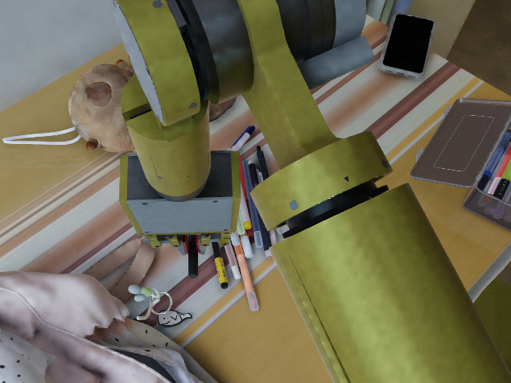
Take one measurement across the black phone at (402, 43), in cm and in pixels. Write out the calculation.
Real span ≈ 7.4 cm
Opposite edges: (385, 40), (430, 50)
Span in the image = √((430 - 385)² + (50 - 40)²) = 46 px
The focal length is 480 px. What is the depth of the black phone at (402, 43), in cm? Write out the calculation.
Depth = focal length × real span / span in the image = 480 × 7.4 / 46 = 77.2 cm
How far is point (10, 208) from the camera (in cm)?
66.7
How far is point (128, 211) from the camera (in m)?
0.377
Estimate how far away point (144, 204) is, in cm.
36.3
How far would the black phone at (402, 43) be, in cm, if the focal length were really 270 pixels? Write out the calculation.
Depth = focal length × real span / span in the image = 270 × 7.4 / 46 = 43.4 cm
